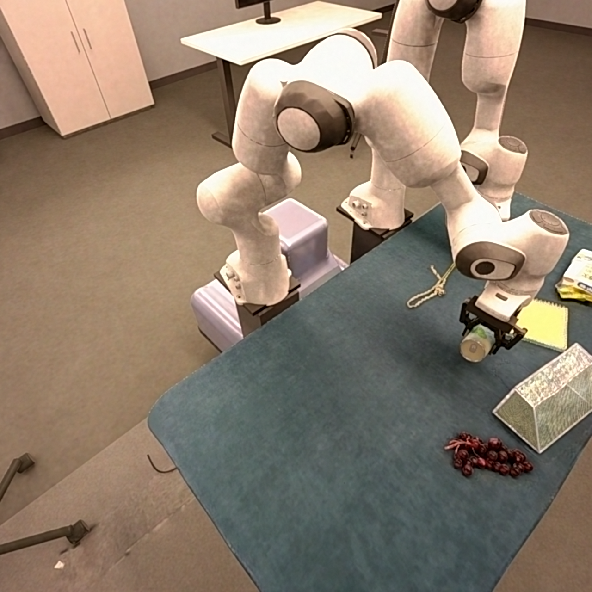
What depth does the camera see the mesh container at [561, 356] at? 32.4 inches
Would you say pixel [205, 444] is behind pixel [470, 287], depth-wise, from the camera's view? no
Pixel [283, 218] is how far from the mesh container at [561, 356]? 34.1 inches
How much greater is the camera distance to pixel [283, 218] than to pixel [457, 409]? 17.5 inches
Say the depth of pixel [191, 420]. 34.7 inches
